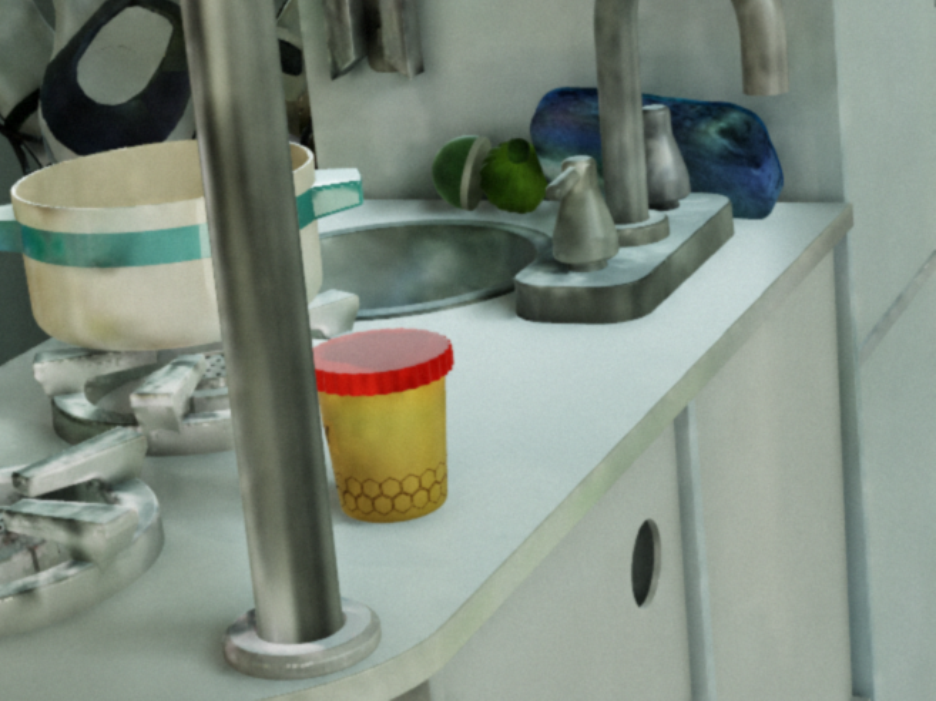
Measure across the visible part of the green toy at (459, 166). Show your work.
Actual size ~ 3.6 cm
Edges: (452, 205), (465, 135)
Size in pixels = sqrt((465 - 452)**2 + (205 - 135)**2) = 71 px
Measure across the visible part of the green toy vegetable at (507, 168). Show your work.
Actual size ~ 3.7 cm
Edges: (498, 144), (524, 213)
Size in pixels = sqrt((524 - 498)**2 + (213 - 144)**2) = 74 px
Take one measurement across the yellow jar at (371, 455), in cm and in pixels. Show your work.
Actual size ~ 3.9 cm
Edges: (330, 460), (447, 446)
Size in pixels = sqrt((447 - 330)**2 + (460 - 446)**2) = 118 px
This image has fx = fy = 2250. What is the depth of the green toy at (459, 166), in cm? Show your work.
Depth = focal length * actual size / size in pixels = 2250 * 3.6 / 71 = 114.1 cm
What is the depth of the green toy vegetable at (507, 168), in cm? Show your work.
Depth = focal length * actual size / size in pixels = 2250 * 3.7 / 74 = 112.5 cm
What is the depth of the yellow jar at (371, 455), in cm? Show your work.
Depth = focal length * actual size / size in pixels = 2250 * 3.9 / 118 = 74.4 cm
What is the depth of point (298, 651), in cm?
64.6
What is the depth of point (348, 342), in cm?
76.3
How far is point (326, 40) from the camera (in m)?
1.163
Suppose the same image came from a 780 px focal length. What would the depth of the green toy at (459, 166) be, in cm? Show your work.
Depth = focal length * actual size / size in pixels = 780 * 3.6 / 71 = 39.5 cm
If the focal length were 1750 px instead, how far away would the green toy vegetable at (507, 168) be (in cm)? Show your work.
Depth = focal length * actual size / size in pixels = 1750 * 3.7 / 74 = 87.5 cm
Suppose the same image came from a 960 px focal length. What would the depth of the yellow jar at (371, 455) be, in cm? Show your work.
Depth = focal length * actual size / size in pixels = 960 * 3.9 / 118 = 31.7 cm
